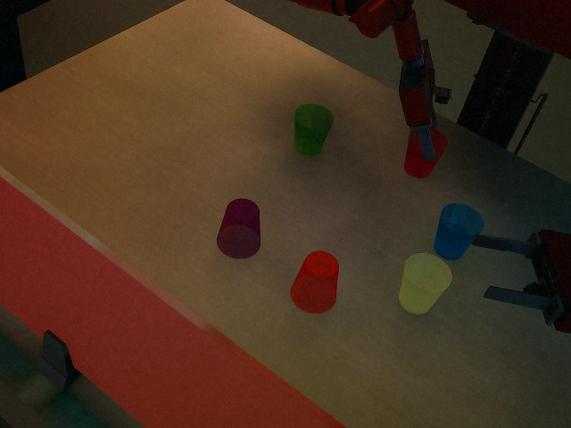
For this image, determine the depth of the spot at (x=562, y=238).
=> 3.4 ft
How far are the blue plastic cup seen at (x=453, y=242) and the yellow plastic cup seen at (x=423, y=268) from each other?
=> 0.3 ft
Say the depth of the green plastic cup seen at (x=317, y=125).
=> 4.5 ft
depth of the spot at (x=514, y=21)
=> 4.1 ft
